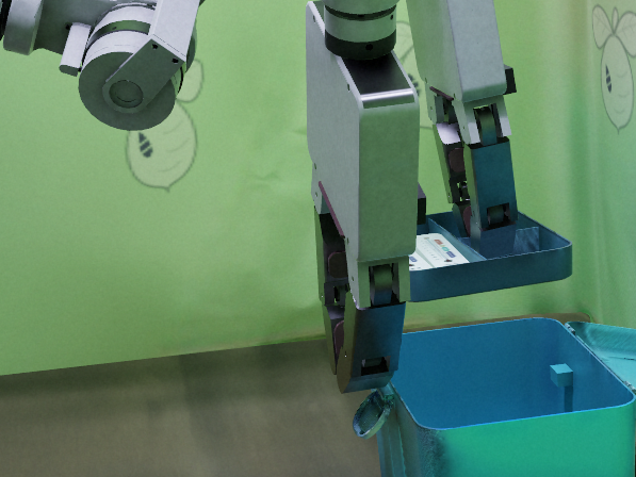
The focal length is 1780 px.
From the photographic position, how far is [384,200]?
114.9 centimetres

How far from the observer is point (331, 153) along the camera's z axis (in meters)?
1.211

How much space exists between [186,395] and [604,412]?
58.0cm

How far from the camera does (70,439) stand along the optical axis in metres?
1.624

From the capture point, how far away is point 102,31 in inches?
59.99

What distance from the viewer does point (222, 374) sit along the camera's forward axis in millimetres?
1769

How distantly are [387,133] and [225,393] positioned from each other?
644 mm

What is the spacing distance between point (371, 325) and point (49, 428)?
1.735ft

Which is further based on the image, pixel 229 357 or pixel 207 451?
pixel 229 357

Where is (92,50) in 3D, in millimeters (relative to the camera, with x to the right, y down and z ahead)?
(-192, -160, 1516)

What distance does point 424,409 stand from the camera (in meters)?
1.445

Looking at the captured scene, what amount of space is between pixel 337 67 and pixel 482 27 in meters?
0.353

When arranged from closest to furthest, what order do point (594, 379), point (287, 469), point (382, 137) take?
point (382, 137) → point (594, 379) → point (287, 469)

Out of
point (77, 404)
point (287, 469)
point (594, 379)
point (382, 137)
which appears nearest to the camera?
point (382, 137)

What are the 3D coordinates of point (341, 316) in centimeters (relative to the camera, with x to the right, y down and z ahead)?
(1.7, 5.8, 131.9)

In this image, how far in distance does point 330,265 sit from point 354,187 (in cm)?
15.6

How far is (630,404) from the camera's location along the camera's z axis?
1.242 metres

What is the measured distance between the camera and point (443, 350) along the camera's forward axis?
143.8 centimetres

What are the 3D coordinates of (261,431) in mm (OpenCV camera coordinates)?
(-51, 174, 1607)

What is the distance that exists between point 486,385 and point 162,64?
380mm

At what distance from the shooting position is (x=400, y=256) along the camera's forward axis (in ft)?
3.883

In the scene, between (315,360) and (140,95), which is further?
(315,360)

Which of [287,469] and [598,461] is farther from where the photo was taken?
[287,469]
